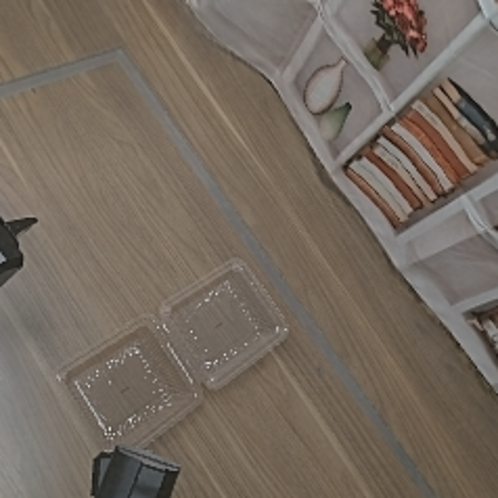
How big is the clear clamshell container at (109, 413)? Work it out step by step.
Physical size ≈ 31.0 cm
Edge pixels: (75, 421), (271, 301)
Size in the image = √((271 - 75)² + (421 - 301)²) = 230 px
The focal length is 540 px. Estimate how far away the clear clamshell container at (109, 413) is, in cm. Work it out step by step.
Distance = focal length × physical size / size in the image = 540 × 31.0 / 230 = 72.8 cm
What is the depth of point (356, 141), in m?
0.866
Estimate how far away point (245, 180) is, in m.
0.909
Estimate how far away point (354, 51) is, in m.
0.815
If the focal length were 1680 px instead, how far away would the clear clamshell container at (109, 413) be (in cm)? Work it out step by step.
Distance = focal length × physical size / size in the image = 1680 × 31.0 / 230 = 226.4 cm
